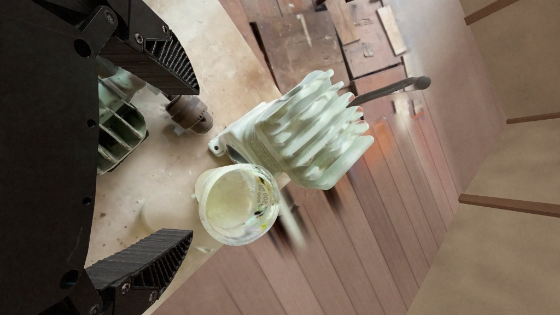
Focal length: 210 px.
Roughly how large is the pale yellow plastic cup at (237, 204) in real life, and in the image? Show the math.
Actual span ≈ 9.6 cm
Edge pixels: (199, 212), (280, 196)
Span in the image = √((280 - 199)² + (212 - 196)²) = 83 px
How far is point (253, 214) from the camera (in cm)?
29.5
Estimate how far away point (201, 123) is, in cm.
34.8
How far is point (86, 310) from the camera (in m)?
0.080
